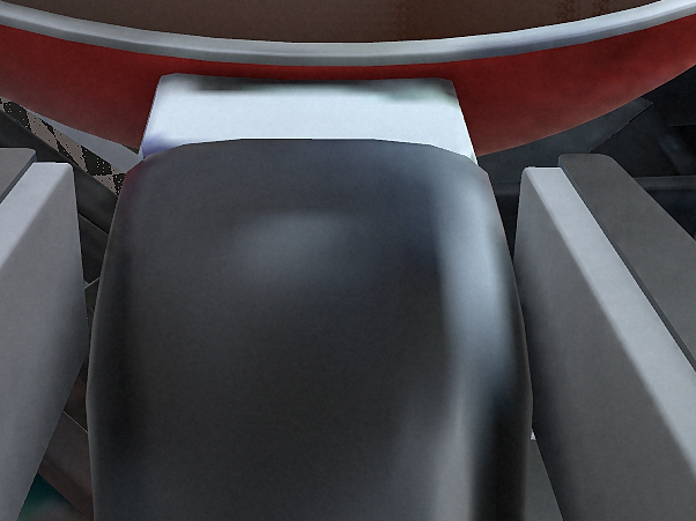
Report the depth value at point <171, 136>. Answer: That's 9.9 cm.
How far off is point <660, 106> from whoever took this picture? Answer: That's 39.6 cm.
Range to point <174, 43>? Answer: Around 10.8 cm.
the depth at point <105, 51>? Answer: Depth: 11.1 cm.
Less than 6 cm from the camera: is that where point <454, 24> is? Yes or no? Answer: No
